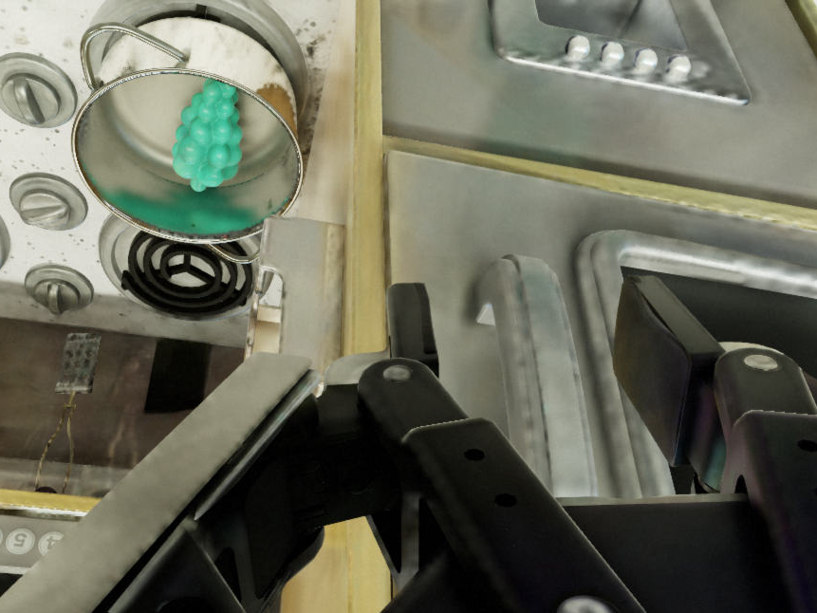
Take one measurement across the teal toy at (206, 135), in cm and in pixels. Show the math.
Actual span ≈ 3.9 cm
Edges: (176, 129), (240, 142)
Span in pixels = √((240 − 176)² + (142 − 129)²) = 65 px
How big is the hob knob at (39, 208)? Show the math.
Actual span ≈ 3.6 cm
Edges: (19, 208), (70, 208)
Span in pixels = 70 − 19 = 51 px
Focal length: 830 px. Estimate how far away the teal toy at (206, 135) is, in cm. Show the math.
Depth = focal length × actual span / span in pixels = 830 × 3.9 / 65 = 49.8 cm
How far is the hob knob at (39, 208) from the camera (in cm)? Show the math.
Depth = focal length × actual span / span in pixels = 830 × 3.6 / 51 = 58.6 cm
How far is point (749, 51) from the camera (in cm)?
45.4
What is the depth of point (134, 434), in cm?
66.7
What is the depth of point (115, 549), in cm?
8.4
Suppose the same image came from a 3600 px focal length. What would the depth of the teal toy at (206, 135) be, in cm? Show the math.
Depth = focal length × actual span / span in pixels = 3600 × 3.9 / 65 = 216.0 cm
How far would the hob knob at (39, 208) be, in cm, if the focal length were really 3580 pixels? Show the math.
Depth = focal length × actual span / span in pixels = 3580 × 3.6 / 51 = 252.7 cm
